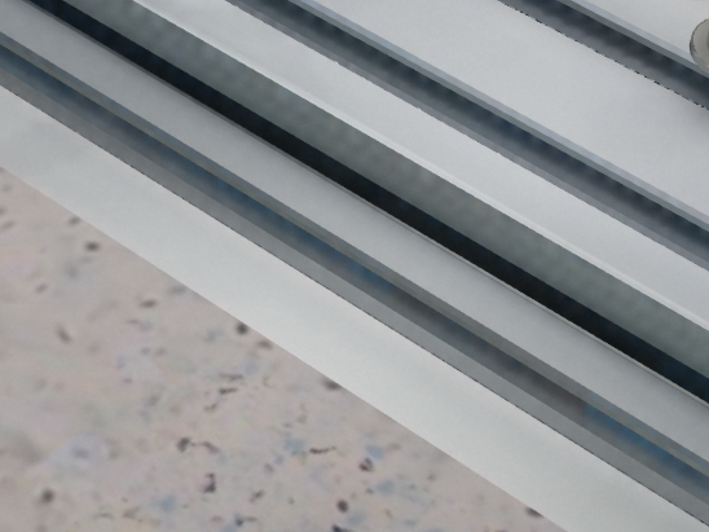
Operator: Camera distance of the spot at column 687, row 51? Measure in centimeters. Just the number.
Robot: 30.8
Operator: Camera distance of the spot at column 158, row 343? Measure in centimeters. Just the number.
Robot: 26.5
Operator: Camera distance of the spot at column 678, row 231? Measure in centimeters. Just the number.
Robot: 29.2
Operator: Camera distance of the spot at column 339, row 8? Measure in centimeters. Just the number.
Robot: 31.4
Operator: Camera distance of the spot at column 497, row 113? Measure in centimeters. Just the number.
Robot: 30.1
